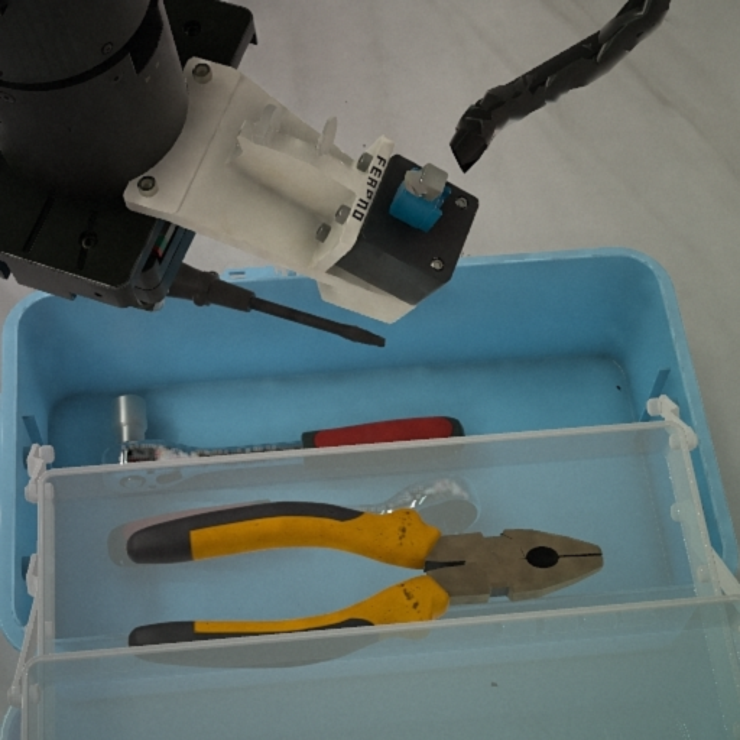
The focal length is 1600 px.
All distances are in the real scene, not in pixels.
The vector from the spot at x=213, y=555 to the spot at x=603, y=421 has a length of 20 cm.
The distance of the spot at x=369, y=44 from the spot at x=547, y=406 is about 22 cm.
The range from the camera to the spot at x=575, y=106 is 78 cm.
